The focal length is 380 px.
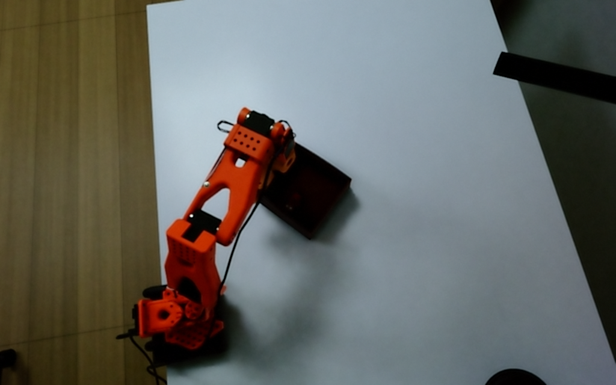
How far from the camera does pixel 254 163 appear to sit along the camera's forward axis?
0.441 metres

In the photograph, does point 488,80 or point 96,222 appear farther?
point 96,222

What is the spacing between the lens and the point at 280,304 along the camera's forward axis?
24.70 inches

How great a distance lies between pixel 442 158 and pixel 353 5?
1.207 ft

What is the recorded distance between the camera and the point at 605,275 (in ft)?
3.332

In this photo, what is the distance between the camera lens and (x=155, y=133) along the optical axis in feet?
2.331

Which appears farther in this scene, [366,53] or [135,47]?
[135,47]

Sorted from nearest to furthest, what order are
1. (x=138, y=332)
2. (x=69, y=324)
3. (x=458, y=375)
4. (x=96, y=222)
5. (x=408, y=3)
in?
(x=138, y=332), (x=458, y=375), (x=408, y=3), (x=69, y=324), (x=96, y=222)

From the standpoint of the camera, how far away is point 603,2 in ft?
2.935

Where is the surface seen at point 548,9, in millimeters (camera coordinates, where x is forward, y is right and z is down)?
(1073, 675, -514)

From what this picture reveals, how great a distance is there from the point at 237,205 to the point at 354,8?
557 millimetres

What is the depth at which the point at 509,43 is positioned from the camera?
1270 mm

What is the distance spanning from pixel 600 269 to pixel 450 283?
68.2 centimetres

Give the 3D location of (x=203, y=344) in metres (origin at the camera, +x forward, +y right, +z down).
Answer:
(0.509, -0.139, 0.202)

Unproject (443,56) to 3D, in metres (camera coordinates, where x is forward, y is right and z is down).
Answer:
(0.750, 0.266, -0.266)

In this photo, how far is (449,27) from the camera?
769 millimetres

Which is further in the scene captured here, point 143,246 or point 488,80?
point 143,246

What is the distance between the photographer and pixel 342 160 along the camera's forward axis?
694mm

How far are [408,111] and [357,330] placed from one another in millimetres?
404

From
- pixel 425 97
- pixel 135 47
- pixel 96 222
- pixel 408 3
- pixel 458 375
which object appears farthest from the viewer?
pixel 135 47

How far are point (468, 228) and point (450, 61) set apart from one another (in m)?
0.330

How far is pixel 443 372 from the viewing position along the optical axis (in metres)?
0.598

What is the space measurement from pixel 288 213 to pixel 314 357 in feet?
0.776
